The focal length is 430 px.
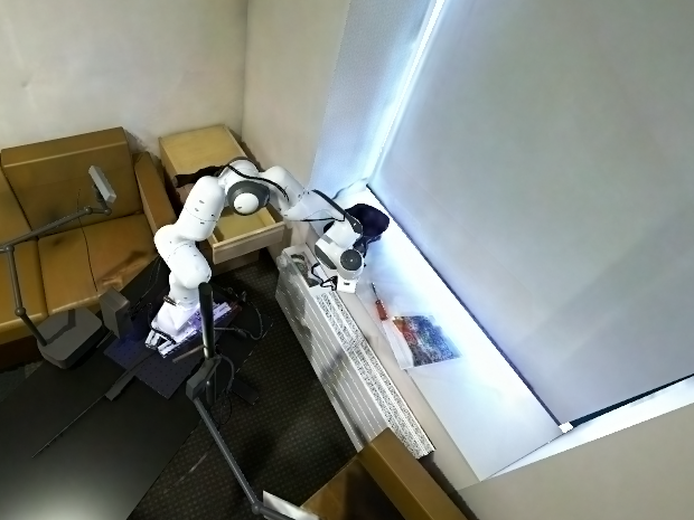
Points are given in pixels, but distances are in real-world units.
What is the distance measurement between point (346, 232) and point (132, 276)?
3.953ft

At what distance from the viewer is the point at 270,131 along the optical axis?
215.0cm

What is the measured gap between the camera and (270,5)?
178.1 centimetres

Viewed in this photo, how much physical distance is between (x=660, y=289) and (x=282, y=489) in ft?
5.48

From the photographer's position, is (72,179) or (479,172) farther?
(72,179)

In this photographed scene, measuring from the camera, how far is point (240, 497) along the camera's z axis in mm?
1939

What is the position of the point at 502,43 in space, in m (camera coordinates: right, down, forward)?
(0.447, -0.659, 1.414)

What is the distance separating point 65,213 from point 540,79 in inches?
83.58

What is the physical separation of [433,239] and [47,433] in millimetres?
1634

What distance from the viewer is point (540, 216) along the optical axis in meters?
1.49

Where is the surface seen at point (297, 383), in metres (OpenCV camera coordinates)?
(-0.296, 0.682, 2.346)

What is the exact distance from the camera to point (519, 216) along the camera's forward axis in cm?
154.5

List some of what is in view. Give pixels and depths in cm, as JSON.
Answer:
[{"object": "printed picture sheet", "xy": [423, 348], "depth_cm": 176.2}]

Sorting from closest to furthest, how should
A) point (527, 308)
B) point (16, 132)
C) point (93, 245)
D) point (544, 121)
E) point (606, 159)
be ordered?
point (606, 159), point (544, 121), point (527, 308), point (16, 132), point (93, 245)

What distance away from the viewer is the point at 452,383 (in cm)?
170.8

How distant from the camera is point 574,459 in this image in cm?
119.1

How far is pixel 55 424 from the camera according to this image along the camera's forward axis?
126.2 cm

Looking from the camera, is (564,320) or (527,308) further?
(527,308)
